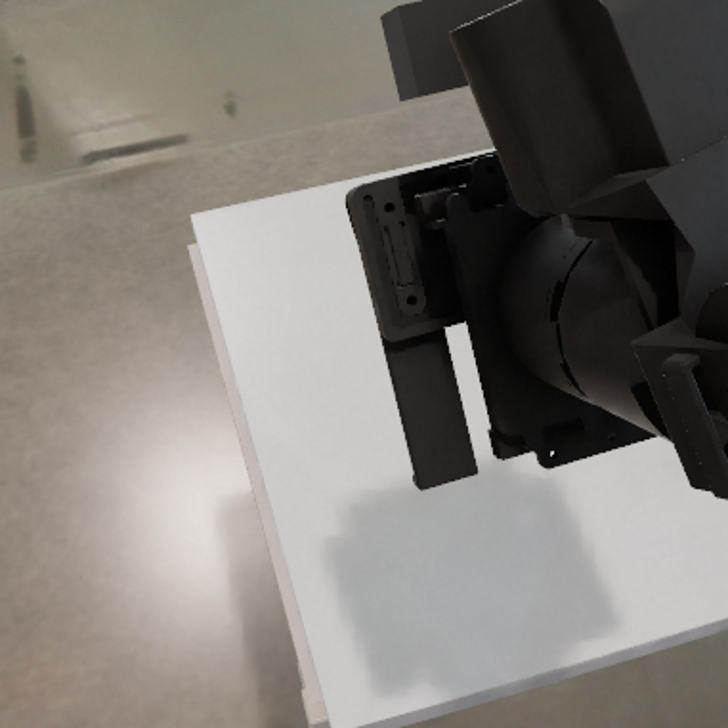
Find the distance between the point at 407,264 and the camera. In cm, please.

about 41.6 cm

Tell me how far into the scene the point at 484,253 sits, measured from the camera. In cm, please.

about 40.2 cm

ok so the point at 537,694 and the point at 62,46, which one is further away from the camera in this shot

the point at 62,46

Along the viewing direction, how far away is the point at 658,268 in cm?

about 30.0 cm

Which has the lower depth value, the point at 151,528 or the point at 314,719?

the point at 314,719

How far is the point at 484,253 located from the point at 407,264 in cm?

about 2.7 cm

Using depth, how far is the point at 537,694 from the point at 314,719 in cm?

about 82.2 cm

